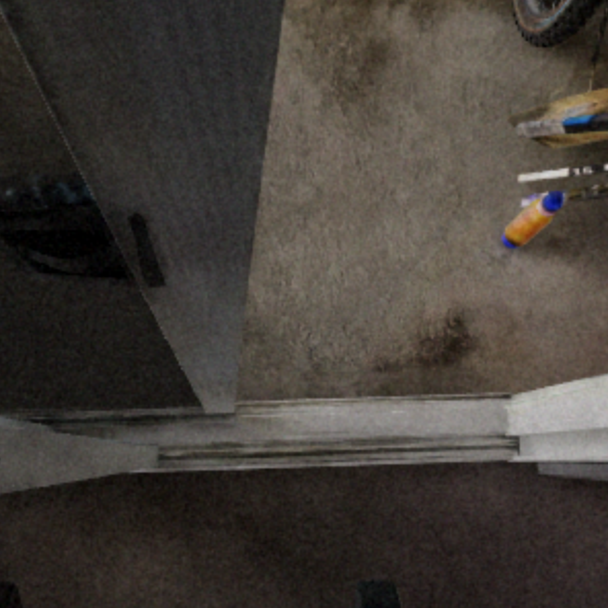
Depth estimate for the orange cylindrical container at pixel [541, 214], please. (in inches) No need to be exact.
54 in.
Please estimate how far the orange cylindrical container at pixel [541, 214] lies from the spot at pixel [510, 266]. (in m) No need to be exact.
0.15 m.
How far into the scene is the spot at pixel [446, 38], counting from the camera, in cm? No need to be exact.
160 cm.
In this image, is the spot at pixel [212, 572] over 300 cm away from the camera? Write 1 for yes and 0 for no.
0
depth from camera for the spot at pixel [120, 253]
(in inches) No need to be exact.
10 in.
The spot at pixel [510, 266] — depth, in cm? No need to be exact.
149 cm.
